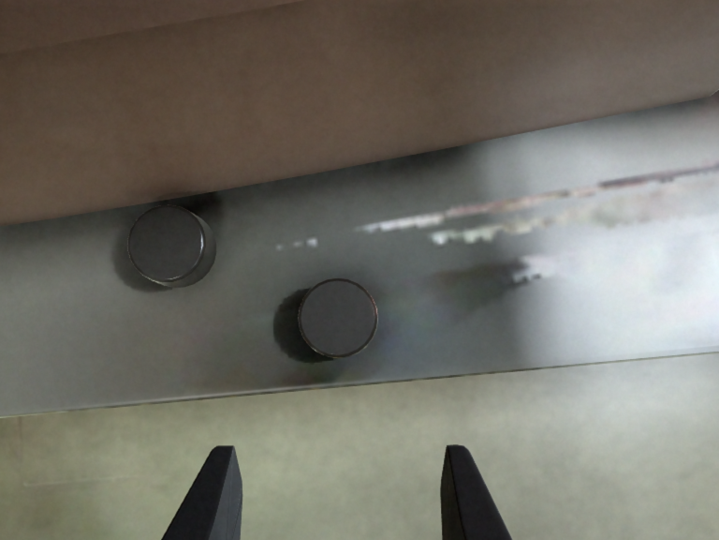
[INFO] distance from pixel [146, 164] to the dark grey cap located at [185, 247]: 0.023 m
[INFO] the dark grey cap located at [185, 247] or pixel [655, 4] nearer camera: pixel [655, 4]
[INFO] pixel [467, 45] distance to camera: 0.110 m
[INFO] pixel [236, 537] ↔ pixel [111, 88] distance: 0.072 m
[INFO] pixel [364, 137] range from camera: 0.147 m
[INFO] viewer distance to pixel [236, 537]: 0.119 m
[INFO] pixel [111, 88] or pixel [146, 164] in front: pixel [111, 88]
